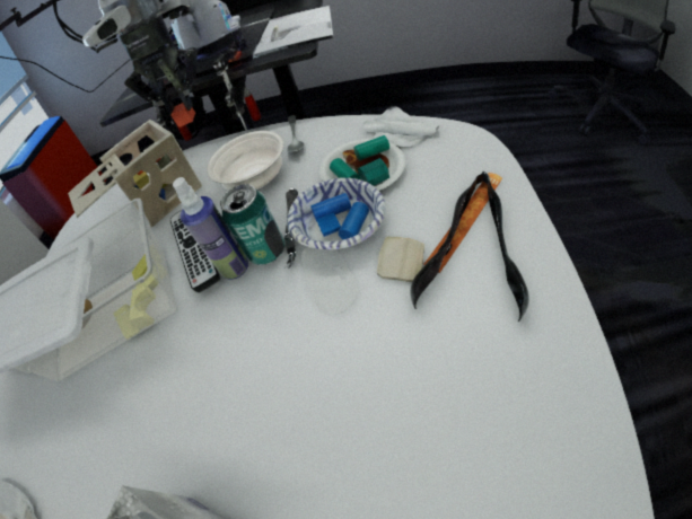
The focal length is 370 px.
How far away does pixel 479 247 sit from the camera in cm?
51.7

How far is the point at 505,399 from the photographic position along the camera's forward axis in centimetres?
38.6

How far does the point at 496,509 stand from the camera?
0.32 meters

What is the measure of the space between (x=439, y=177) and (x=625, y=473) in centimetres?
52.5

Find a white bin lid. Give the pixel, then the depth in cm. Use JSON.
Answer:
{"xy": [44, 306], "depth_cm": 45.2}

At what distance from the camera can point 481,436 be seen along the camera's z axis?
1.208 feet

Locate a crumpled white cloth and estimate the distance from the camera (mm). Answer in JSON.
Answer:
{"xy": [394, 121], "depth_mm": 703}

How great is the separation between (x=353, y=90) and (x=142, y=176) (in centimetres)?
192.3

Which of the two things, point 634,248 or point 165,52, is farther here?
point 634,248

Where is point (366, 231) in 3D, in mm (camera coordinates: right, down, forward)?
(28, -39, 521)

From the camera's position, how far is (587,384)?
370 millimetres

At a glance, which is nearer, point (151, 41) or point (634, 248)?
point (151, 41)

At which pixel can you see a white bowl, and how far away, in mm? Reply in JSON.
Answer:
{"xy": [253, 149], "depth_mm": 726}

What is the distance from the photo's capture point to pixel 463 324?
17.88 inches

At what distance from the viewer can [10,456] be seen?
42.4 cm

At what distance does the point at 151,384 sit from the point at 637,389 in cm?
137.4

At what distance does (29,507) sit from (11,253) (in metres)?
1.70

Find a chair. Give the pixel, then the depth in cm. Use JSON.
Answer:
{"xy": [583, 41], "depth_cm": 140.3}

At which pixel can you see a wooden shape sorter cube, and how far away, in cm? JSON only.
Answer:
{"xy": [148, 160], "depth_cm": 61.4}

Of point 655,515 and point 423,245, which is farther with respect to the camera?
point 655,515

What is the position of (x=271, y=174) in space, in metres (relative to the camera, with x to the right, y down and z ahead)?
(-0.134, -0.154, 0.654)

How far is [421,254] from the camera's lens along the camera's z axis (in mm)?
521

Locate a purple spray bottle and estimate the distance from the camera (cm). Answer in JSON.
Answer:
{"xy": [222, 238], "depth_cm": 50.2}
